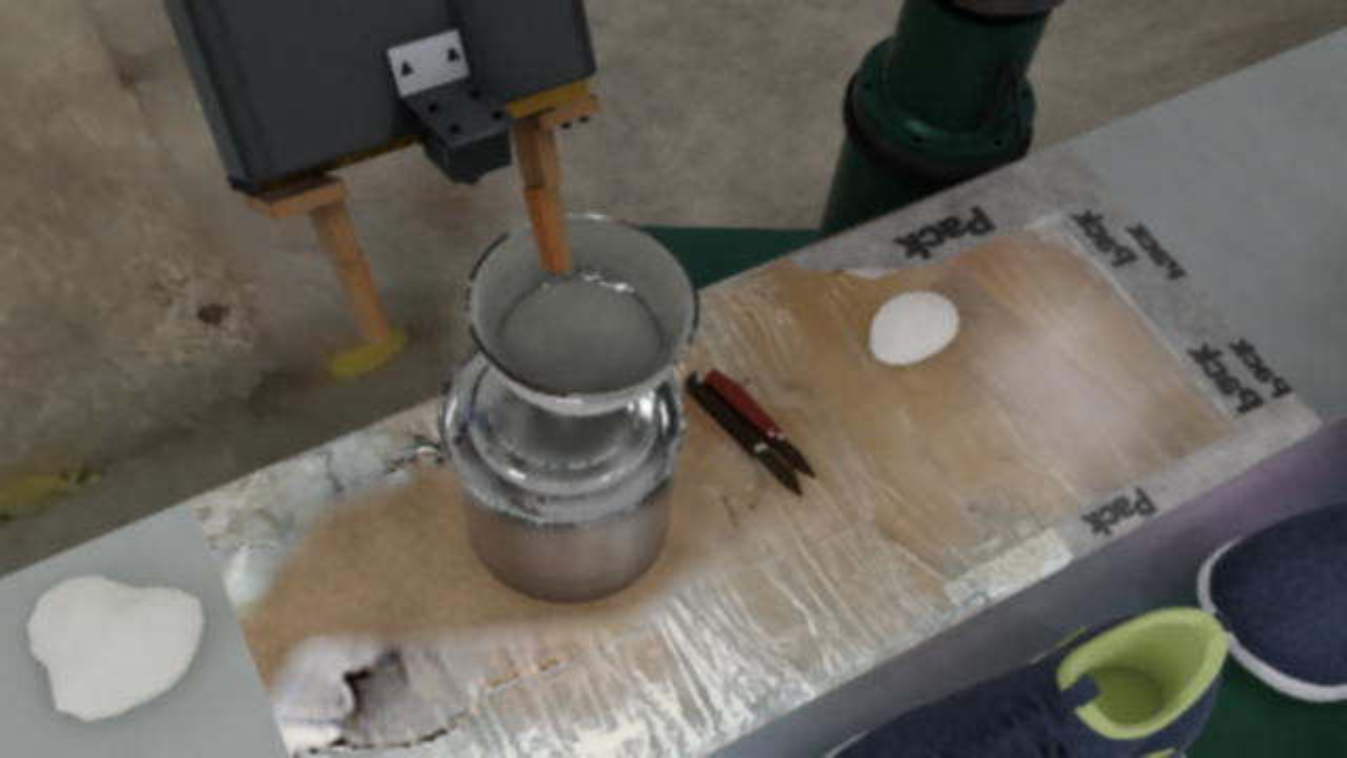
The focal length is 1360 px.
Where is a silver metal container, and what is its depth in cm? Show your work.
Position in the image: (516, 407)
Edge pixels: (444, 385), (687, 429)
Apparent size = sqrt((687 - 444)**2 + (429 - 385)**2) = 247 px
Real size ~ 12.8 cm
Depth = focal length * real size / apparent size = 1360 * 12.8 / 247 = 70.5 cm
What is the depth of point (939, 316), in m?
0.877
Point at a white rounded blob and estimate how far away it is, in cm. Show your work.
Position in the image: (108, 657)
Edge pixels: (29, 638), (189, 664)
Apparent size = sqrt((189 - 29)**2 + (664 - 638)**2) = 162 px
Real size ~ 8.5 cm
Depth = focal length * real size / apparent size = 1360 * 8.5 / 162 = 71.4 cm
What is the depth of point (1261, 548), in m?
0.788
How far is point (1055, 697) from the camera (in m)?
0.656
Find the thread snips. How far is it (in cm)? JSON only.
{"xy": [725, 409], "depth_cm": 83.2}
